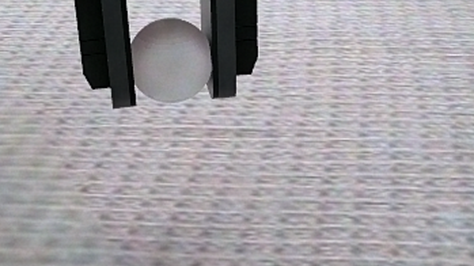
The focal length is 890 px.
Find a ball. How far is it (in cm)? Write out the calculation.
Position in the image: (158, 72)
Endpoints: (167, 17), (175, 102)
Span in pixels = sqrt((175 - 167)**2 + (102 - 17)**2) = 85 px
Real span ~ 2.4 cm
Distance from the camera = focal length * real span / span in pixels = 890 * 2.4 / 85 = 25.1 cm
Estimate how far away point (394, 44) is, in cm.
40.8
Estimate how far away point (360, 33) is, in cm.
42.0
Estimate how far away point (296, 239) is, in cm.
27.2
